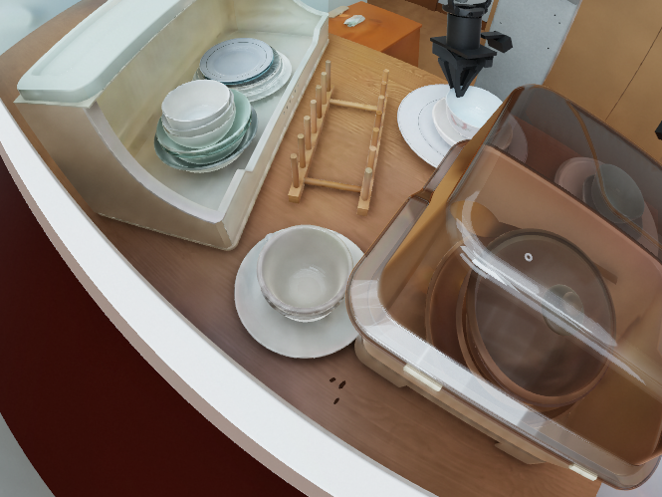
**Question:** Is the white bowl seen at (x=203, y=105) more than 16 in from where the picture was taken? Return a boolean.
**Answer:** True

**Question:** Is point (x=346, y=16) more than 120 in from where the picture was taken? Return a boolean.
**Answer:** False

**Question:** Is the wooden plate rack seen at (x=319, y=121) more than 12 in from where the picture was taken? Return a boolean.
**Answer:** True

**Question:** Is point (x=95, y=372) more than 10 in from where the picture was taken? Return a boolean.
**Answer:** True

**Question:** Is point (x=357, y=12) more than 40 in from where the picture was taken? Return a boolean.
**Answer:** True

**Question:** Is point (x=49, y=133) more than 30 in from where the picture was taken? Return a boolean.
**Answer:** False

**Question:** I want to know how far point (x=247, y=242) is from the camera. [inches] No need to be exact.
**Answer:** 20 in.

